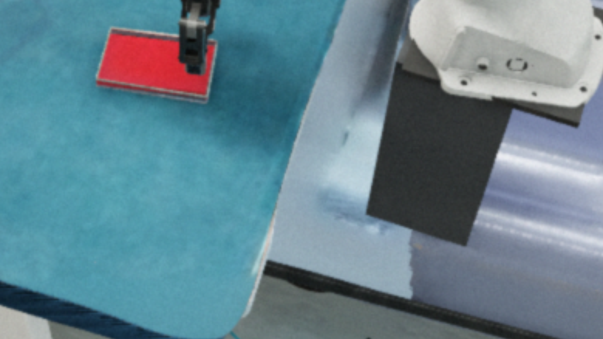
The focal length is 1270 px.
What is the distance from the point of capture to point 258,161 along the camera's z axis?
4.416ft

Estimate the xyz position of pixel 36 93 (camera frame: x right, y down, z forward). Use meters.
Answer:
(-0.288, -0.082, 1.376)

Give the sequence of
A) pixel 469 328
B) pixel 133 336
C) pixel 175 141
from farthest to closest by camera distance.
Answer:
pixel 469 328, pixel 175 141, pixel 133 336

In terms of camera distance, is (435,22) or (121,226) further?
(435,22)

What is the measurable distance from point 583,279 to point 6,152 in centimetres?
81.5

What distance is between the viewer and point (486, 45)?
1.37m

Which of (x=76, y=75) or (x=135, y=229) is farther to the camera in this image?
(x=76, y=75)

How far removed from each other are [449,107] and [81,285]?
1.573 feet

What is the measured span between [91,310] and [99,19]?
36.3 centimetres

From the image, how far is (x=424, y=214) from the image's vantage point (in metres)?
1.67

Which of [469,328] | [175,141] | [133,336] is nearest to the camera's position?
[133,336]

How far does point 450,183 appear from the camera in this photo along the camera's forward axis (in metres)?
1.59

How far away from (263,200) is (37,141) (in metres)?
0.25

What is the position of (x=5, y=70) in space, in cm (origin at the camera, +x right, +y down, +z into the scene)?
(-32.6, -10.9, 139.0)

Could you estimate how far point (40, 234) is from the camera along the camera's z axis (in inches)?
50.49

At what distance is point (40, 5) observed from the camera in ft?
4.73

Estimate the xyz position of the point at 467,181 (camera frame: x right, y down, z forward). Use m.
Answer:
(0.205, 0.015, 1.575)

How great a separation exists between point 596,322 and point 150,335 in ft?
2.62

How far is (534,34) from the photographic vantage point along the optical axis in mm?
1353

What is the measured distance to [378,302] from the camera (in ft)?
6.26

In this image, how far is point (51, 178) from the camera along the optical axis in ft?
4.33

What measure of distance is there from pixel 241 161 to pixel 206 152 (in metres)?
0.04
